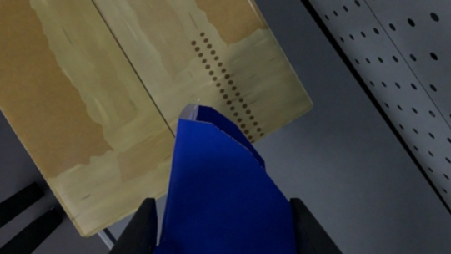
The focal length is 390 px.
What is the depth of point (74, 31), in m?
0.206
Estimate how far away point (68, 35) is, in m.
0.206
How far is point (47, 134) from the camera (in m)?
0.210
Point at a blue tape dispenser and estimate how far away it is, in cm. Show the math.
Location: (221, 180)
Opposite edges: (166, 199), (287, 199)
Span in the image = 287 - 166 = 121 px
True span ≈ 3.6 cm
Distance = focal length * true span / span in the image = 390 * 3.6 / 121 = 11.6 cm
